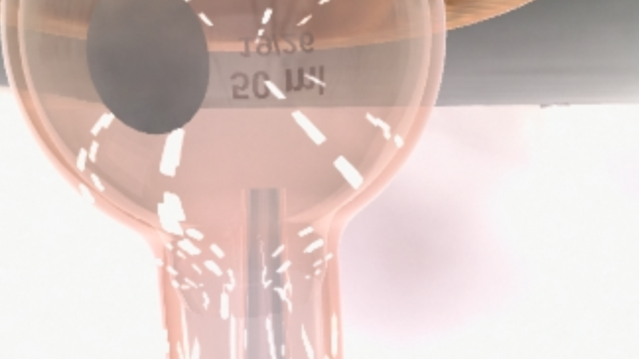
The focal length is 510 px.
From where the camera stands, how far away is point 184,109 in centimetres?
4.0

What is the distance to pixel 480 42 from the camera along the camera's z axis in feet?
0.84

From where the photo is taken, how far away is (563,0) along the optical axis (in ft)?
0.60

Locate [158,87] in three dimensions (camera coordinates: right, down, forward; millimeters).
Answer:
(-13, -7, 39)

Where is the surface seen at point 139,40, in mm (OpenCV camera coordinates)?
(-14, -11, 38)

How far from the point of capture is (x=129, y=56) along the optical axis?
3.9 centimetres

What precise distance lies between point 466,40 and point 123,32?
237 millimetres

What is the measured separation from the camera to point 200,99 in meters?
0.04

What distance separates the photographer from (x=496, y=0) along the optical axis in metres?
0.07

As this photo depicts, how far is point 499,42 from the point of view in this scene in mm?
258

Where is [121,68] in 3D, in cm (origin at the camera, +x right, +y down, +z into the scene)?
(-1.6, -0.9, 3.9)

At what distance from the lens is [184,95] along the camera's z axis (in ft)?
0.13

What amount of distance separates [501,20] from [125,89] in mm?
202

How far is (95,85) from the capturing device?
0.04 meters
